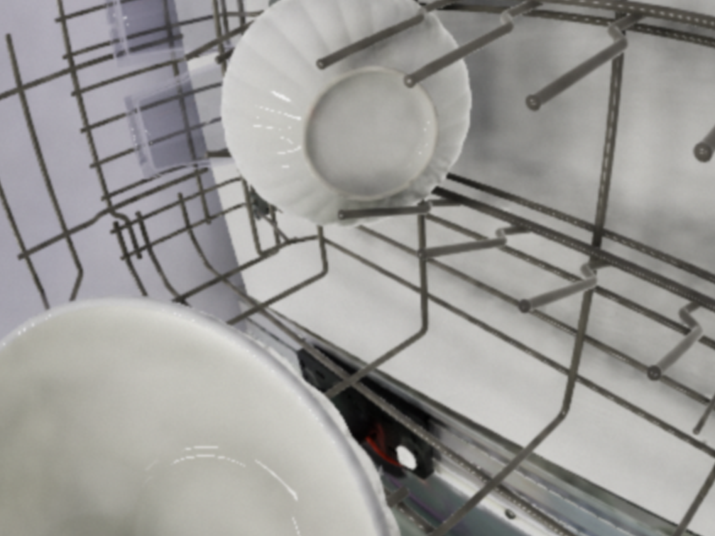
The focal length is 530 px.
(1) In terms of distance to the camera, which is greater: pixel x=514, y=136 or pixel x=671, y=4?
Solution: pixel x=514, y=136
(2) Which is farther away in this picture, pixel x=634, y=462 or pixel x=516, y=516?
Solution: pixel x=516, y=516
(3) How far does pixel x=514, y=136 sit from pixel x=70, y=147, in centimeters? No need to be exact. Just the number.
Solution: 52
(4) Would pixel x=70, y=147 be more than 28 centimeters from the camera in this shot?
Solution: yes
(5) In the actual world, pixel x=516, y=516 is how far from pixel x=577, y=34, in centimeters? No need to be exact. Just the number.
Solution: 37
